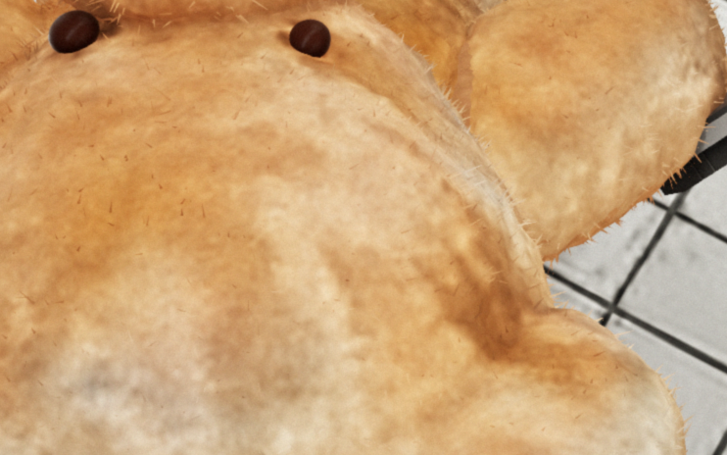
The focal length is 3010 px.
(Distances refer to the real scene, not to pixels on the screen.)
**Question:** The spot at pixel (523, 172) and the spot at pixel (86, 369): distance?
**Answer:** ~6 inches

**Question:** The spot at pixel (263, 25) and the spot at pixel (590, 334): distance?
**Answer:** ~4 inches

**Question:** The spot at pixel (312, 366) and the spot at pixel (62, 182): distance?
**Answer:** ~3 inches

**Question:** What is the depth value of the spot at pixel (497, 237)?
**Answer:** ~26 inches

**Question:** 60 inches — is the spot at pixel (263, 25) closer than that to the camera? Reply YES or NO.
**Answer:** YES

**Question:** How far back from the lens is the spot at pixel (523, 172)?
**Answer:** ~29 inches

